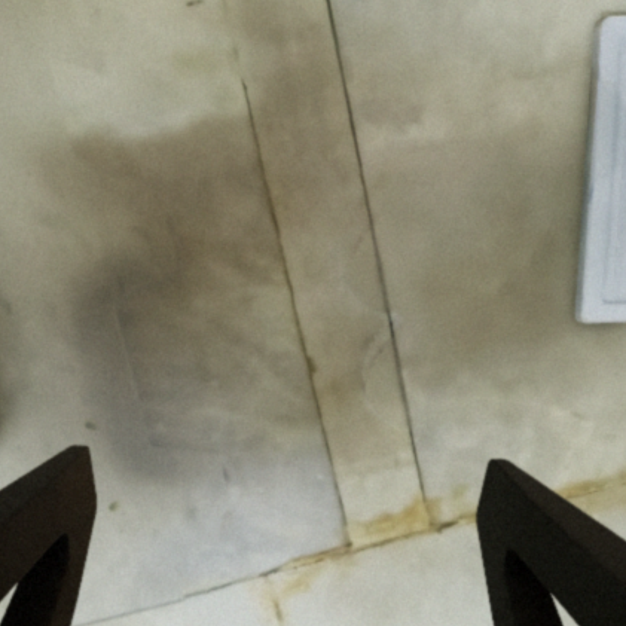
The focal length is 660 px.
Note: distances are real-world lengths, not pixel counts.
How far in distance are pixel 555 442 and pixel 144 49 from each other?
526mm

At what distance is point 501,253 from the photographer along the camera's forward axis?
2.039ft

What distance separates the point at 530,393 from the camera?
0.65 meters

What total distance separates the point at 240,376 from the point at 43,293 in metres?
0.19

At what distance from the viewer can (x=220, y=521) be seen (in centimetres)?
62.9

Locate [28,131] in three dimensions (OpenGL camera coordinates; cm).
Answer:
(-24.1, 15.3, -55.2)

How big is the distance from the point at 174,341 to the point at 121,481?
145mm

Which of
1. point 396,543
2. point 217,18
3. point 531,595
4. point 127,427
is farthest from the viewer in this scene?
point 396,543

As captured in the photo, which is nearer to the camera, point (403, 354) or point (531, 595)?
point (531, 595)

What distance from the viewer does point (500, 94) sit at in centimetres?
59.8

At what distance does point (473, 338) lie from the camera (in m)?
0.63

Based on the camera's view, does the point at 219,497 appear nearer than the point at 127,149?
No

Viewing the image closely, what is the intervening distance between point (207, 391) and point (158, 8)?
0.33 m

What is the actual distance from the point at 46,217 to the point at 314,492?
355 mm

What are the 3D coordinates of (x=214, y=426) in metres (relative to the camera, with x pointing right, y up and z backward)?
(-0.093, -0.107, -0.613)

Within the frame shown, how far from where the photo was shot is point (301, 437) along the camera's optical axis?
2.054ft

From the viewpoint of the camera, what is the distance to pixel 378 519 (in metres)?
0.65

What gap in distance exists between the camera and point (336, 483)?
25.12 inches

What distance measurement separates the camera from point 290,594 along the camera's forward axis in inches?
25.63

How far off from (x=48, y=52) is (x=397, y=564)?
0.57 m

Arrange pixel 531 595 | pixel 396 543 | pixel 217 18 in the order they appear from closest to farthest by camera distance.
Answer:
pixel 531 595
pixel 217 18
pixel 396 543

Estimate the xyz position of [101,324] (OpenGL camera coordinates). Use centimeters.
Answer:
(-19.1, -1.1, -58.5)
